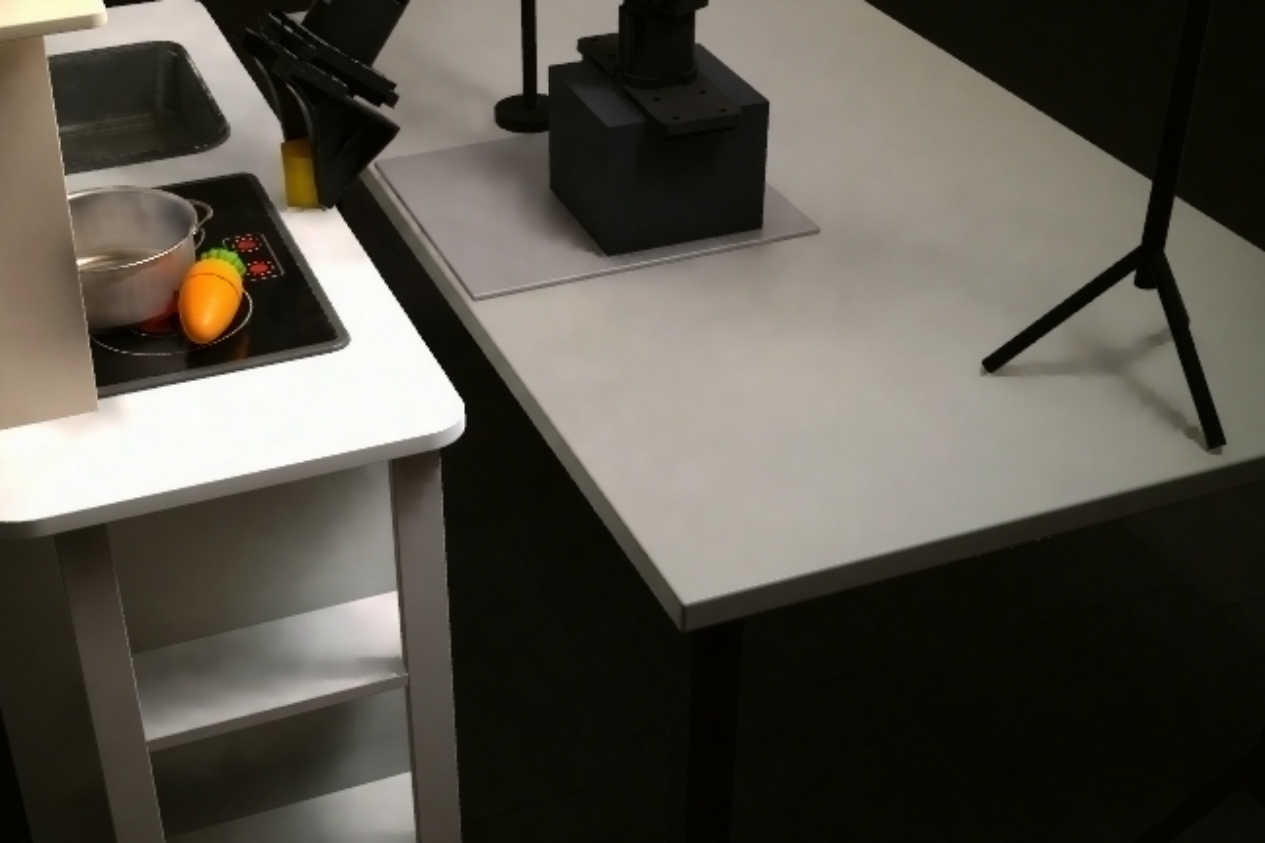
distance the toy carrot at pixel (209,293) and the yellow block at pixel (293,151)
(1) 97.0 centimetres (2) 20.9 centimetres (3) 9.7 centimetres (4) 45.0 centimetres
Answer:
2
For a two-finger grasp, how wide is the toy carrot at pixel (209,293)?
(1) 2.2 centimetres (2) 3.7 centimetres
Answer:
2
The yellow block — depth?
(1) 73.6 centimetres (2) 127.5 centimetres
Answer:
2
